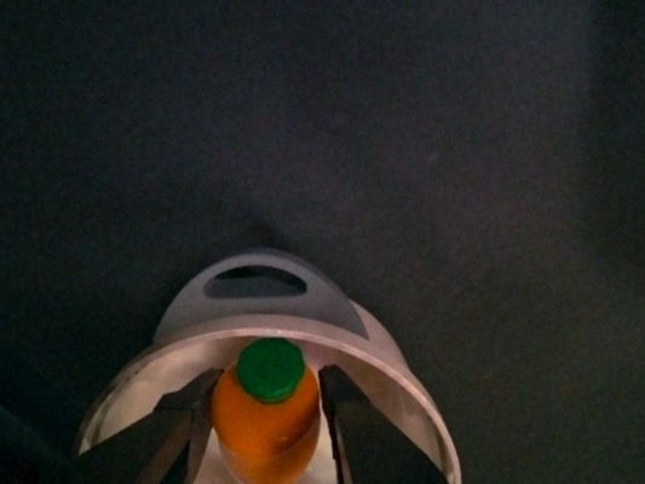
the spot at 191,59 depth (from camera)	13.5cm
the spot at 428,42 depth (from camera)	13.4cm
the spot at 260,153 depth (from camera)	14.4cm
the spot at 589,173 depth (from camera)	14.7cm
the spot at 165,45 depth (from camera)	13.4cm
